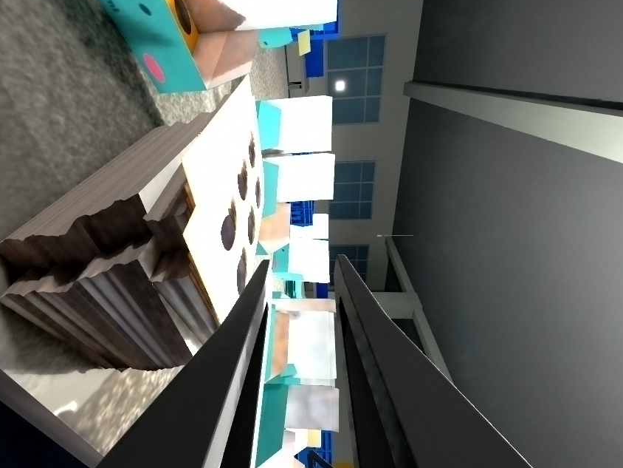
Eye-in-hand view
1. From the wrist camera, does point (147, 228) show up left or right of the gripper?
left
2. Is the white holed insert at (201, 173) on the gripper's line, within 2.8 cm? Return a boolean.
False
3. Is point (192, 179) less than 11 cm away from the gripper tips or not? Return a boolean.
True
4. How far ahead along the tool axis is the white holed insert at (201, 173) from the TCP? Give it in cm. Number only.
4.6
